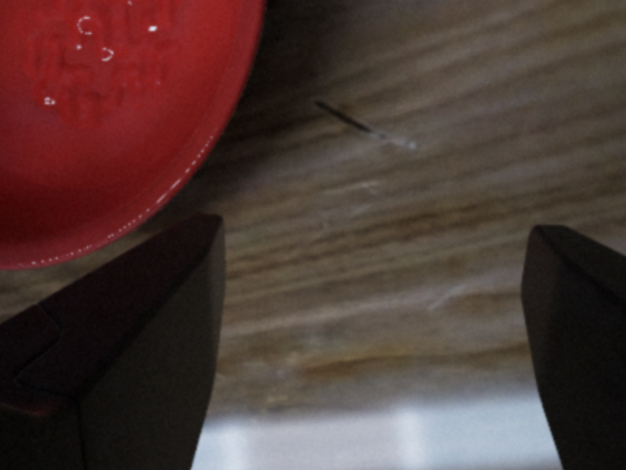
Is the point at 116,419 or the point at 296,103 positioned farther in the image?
the point at 296,103

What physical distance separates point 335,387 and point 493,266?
6.4 centimetres

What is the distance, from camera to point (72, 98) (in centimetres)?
31.2

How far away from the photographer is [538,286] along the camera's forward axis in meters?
0.104

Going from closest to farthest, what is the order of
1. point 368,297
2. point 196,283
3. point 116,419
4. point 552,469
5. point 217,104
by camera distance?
point 116,419 → point 196,283 → point 217,104 → point 552,469 → point 368,297

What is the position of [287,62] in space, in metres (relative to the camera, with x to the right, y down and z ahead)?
(-0.009, -0.057, 0.295)

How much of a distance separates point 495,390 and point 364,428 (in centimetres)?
4.4

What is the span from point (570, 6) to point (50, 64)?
0.179 metres

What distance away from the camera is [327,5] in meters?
0.291

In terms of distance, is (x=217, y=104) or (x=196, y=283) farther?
(x=217, y=104)

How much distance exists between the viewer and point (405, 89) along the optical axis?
0.281 metres

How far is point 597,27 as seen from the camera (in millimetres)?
263

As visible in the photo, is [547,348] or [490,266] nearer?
[547,348]

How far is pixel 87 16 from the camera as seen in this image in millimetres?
312

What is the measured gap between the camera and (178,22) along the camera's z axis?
11.82 inches

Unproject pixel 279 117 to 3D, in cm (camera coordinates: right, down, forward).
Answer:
(-1.1, -3.9, 29.5)

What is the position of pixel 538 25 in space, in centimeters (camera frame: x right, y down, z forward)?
(6.9, -6.4, 26.8)

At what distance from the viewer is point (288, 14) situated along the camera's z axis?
0.296 m

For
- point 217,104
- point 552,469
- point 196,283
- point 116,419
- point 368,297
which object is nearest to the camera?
point 116,419

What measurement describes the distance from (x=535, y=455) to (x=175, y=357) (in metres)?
0.204

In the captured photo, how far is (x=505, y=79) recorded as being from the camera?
0.271 meters

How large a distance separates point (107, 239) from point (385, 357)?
3.71 inches

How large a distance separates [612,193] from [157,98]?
0.152 metres
